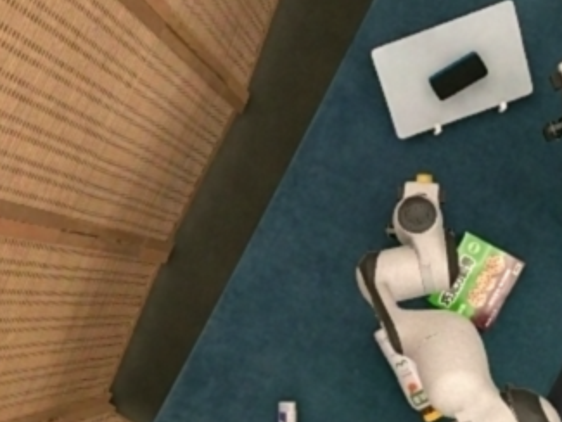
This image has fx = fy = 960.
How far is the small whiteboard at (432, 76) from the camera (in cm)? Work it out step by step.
Real size ≈ 29.7 cm
Opposite edges: (382, 94), (523, 44)
Size in pixels = √((523 − 382)² + (94 − 44)²) = 150 px
Distance from the camera = focal length × real size ÷ size in pixels = 960 × 29.7 ÷ 150 = 190.1 cm
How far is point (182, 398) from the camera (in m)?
2.145
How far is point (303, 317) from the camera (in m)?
2.104
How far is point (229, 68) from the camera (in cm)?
262.7
